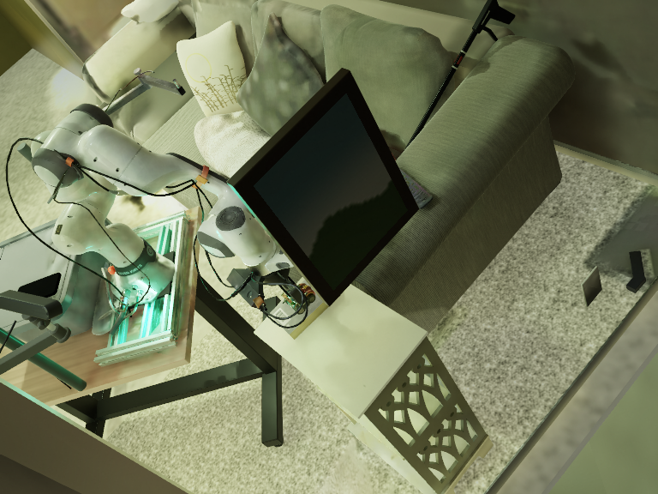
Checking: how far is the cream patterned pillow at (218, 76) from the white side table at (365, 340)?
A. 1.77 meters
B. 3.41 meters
A.
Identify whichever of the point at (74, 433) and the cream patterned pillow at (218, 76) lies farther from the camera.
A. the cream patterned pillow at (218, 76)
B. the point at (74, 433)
A.
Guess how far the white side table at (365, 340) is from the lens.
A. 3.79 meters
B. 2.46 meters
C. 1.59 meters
C.
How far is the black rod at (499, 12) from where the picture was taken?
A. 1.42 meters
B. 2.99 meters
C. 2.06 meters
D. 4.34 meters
C.
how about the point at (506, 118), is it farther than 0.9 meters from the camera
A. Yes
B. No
A.
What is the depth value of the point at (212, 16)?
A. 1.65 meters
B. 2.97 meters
B.
